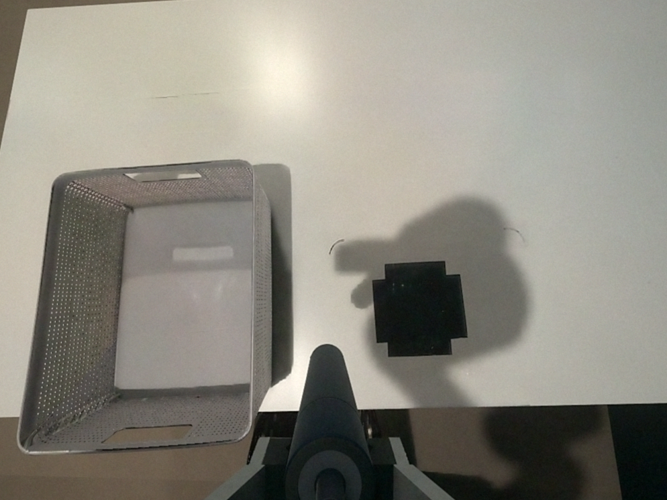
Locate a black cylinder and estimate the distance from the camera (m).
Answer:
[327, 424], 0.111 m

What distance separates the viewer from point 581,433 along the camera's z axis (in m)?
1.098

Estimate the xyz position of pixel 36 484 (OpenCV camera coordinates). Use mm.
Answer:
(-1210, 953, 1108)

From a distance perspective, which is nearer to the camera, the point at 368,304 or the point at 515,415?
the point at 368,304

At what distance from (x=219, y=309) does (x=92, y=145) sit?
41.1 cm

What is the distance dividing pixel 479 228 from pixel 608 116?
0.327 metres

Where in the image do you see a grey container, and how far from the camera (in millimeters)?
(182, 261), 471 millimeters

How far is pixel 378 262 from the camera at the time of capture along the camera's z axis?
0.468m

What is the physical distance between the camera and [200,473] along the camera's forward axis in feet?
3.616

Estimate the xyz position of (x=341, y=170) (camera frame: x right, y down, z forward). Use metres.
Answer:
(0.015, -0.145, 0.497)

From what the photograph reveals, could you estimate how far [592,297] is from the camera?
0.451 m

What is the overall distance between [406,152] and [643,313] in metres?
0.463

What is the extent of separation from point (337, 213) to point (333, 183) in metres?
0.056

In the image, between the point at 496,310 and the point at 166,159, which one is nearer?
the point at 496,310

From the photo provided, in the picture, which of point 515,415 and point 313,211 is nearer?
point 313,211

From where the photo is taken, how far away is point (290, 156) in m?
0.503

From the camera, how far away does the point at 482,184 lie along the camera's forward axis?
0.487m

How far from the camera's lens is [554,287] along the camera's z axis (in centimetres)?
45.5

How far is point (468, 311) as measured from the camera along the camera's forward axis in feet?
1.480
